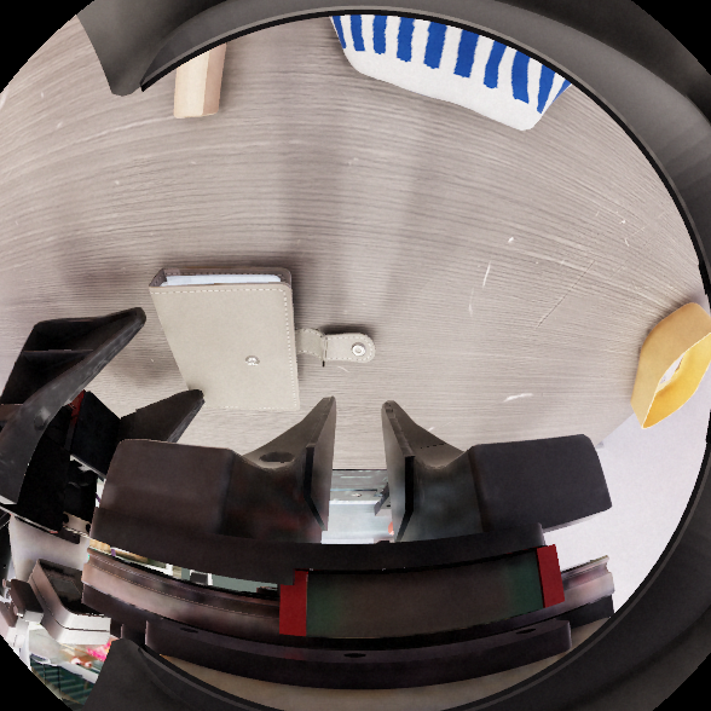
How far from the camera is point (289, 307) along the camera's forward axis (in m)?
0.149

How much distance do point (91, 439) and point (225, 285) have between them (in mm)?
142

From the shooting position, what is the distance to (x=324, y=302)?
0.175 m

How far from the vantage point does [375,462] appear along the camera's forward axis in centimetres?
33.7

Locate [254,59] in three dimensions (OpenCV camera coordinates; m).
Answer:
(-0.041, -0.118, 0.080)

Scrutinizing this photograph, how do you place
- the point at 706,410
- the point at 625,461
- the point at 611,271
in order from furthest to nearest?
the point at 625,461, the point at 706,410, the point at 611,271

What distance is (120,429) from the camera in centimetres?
17.8

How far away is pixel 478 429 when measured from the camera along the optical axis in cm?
30.0

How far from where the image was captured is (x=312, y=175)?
122mm

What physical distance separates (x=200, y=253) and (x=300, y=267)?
5.5 centimetres

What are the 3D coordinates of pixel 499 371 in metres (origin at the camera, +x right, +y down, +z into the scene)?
(0.116, 0.013, 0.231)

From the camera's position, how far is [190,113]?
0.262 ft

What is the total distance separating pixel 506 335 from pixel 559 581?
201mm

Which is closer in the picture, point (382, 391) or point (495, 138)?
point (495, 138)

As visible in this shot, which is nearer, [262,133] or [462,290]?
[262,133]

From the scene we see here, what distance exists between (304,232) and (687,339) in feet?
1.056

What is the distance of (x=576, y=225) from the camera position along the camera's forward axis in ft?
0.454
